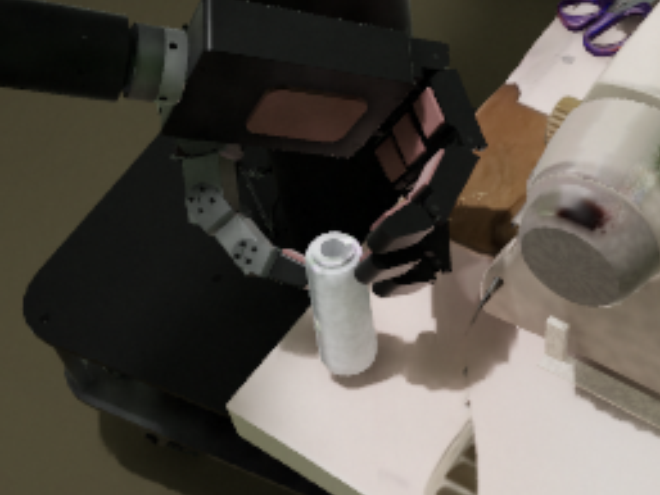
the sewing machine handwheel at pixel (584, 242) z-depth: 51 cm.
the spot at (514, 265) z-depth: 65 cm.
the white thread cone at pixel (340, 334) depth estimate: 64 cm.
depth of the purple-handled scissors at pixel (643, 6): 89 cm.
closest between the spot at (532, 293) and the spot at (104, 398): The spot at (532, 293).
